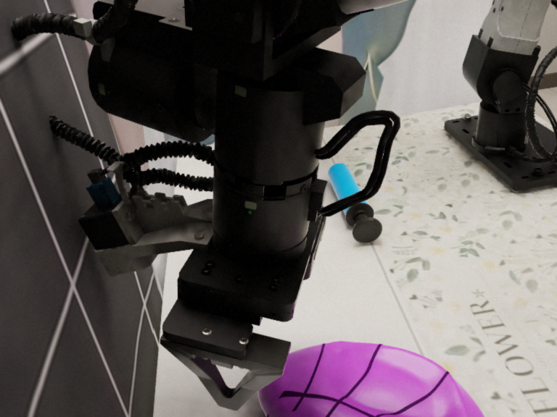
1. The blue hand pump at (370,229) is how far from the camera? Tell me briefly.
Its depth is about 0.558 metres.
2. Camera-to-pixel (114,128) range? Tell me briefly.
It's about 0.511 metres away.
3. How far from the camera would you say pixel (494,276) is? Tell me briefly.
It's 0.508 metres away.
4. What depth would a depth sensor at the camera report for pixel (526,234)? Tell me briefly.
Roughly 0.558 metres from the viewpoint.
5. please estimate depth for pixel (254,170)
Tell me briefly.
Its depth is about 0.249 metres.
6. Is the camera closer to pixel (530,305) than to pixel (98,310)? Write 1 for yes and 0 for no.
0
